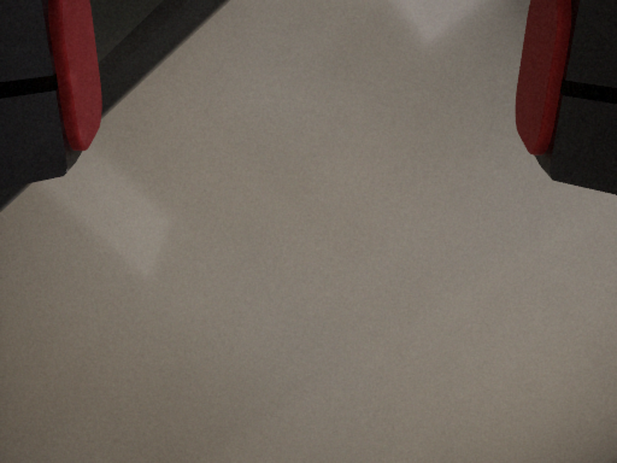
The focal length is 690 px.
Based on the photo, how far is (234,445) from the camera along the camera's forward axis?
1524 mm

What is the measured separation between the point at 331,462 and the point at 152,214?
27.94 inches

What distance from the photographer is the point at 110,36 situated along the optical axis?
211 millimetres

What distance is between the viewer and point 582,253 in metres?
1.299

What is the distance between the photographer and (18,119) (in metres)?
0.131

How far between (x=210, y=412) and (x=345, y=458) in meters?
0.323

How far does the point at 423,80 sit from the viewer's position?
1.137 m

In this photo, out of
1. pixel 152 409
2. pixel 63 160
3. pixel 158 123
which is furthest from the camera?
pixel 152 409

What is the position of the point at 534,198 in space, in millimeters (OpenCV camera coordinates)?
(405, -59, 1242)

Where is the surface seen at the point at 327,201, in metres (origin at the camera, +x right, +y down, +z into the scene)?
(0.033, -0.053, 1.241)

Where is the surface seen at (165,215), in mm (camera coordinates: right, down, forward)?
(-257, -29, 1250)

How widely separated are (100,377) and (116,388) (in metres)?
0.041

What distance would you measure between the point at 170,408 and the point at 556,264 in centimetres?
83.7

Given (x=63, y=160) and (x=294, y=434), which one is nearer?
(x=63, y=160)

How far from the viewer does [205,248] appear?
128.5cm

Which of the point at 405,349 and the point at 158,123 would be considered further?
the point at 405,349

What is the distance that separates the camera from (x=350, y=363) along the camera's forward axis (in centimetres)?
141.8

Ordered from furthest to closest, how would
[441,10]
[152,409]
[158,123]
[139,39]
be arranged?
1. [152,409]
2. [158,123]
3. [441,10]
4. [139,39]

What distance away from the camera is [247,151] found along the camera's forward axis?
1193 mm

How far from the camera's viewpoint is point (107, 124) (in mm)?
1167

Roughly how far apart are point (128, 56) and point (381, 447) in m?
1.438

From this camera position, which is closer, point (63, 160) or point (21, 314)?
point (63, 160)

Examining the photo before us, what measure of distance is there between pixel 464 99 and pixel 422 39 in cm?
12.6
